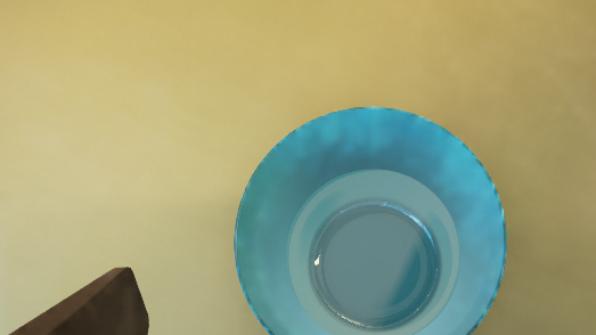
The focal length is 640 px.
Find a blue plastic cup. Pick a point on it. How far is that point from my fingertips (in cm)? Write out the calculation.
Where the fingertips would meet: pixel (384, 278), depth ~ 11.5 cm
Blue plastic cup: pixel (384, 225), depth ~ 22.1 cm
Forward = object depth - fingertip depth = 22.1 - 11.5 = 10.6 cm
Right of the fingertips ~ 0.3 cm
Down from the fingertips ~ -0.1 cm
Straight-line distance = sqrt(forward**2 + right**2 + down**2) = sqrt(10.6**2 + 0.3**2 + (-0.1)**2) = 10.6 cm
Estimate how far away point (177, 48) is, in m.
0.282
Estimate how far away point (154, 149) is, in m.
0.271
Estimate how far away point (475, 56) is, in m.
0.276
